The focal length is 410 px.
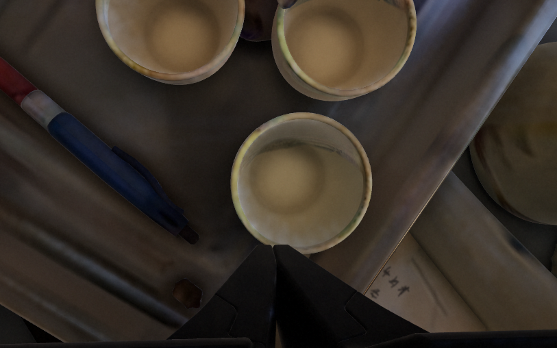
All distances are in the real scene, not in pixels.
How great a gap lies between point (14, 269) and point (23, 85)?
0.281 ft

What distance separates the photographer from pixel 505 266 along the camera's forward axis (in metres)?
0.213

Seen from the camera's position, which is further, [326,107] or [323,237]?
[326,107]

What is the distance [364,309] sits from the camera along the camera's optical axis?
0.226 ft

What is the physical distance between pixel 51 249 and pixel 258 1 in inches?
6.22

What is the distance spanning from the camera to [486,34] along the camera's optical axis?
20.8 cm

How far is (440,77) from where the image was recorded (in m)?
0.217

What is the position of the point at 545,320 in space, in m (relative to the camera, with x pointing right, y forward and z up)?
(0.135, 0.218, -0.074)

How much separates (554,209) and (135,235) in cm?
20.5

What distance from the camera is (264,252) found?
100mm

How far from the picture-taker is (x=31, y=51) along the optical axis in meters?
0.196

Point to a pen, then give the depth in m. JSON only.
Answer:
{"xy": [118, 166], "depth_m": 0.194}

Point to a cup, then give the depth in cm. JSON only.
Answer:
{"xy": [278, 172], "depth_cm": 21.1}

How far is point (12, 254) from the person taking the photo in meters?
0.183

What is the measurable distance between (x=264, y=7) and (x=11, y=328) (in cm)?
42.0

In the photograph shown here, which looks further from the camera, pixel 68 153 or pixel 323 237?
pixel 68 153

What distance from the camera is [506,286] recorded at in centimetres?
21.5

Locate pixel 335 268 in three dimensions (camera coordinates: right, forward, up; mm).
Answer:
(27, 200, -46)

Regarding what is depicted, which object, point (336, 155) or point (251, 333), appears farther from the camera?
point (336, 155)
